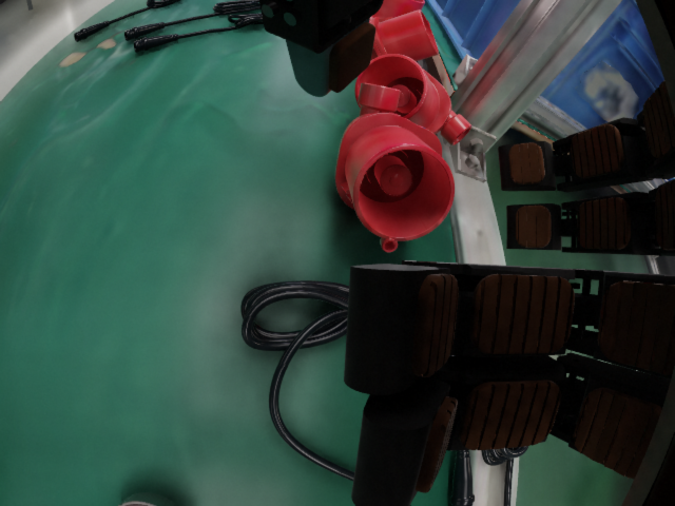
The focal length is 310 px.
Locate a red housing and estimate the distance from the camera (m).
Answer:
(421, 188), 0.159 m

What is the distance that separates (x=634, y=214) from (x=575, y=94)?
279 millimetres

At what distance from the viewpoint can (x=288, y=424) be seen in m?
0.118

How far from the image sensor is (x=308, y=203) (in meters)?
0.169

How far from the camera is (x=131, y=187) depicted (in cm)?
14.2

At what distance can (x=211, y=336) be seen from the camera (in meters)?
0.125

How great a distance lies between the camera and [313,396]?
0.126 metres

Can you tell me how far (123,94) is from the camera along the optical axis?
16.7 cm

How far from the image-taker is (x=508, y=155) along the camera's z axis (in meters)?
0.115

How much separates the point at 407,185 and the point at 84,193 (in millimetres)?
175

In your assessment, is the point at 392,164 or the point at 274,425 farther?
the point at 392,164

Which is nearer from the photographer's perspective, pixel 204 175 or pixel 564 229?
pixel 564 229

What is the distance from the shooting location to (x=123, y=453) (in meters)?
0.090

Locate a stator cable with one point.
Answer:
(283, 291)

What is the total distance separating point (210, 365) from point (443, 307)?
10.8 cm

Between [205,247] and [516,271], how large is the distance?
0.431ft

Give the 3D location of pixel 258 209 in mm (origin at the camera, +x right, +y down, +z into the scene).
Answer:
(-41, -23, 158)

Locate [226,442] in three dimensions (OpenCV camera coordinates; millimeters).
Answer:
(-46, 79, 107)

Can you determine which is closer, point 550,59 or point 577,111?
point 550,59
